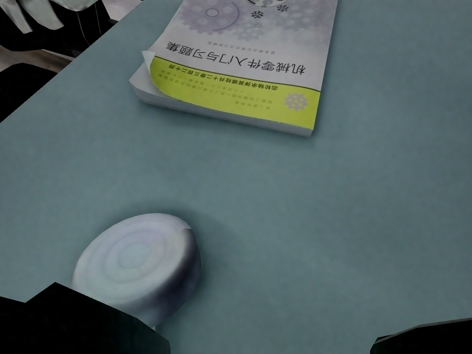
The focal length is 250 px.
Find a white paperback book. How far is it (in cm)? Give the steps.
Location: (216, 55)
Endpoints: (159, 37), (324, 68)
Span in the image = √((324 - 159)² + (68 - 37)²) = 168 px
Physical span ≈ 18.6 cm
Depth = focal length × physical span / span in the image = 250 × 18.6 / 168 = 27.7 cm
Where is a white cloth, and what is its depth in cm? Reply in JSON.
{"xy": [46, 18], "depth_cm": 48.9}
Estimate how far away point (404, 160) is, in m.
0.226
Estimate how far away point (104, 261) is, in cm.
15.9
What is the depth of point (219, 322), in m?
0.175
